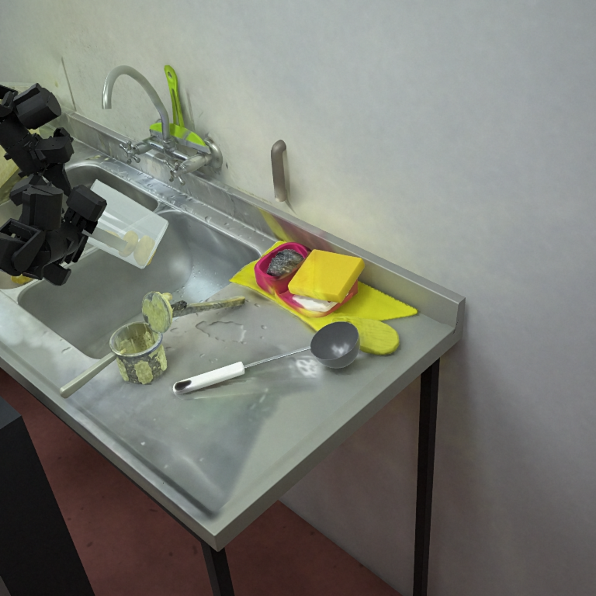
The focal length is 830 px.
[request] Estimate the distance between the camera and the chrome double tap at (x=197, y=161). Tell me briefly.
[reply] 170 cm or so.
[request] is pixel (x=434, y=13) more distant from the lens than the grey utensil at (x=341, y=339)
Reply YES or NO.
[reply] NO
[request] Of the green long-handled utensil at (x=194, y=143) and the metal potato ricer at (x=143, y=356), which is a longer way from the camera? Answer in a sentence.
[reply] I'd go with the green long-handled utensil.
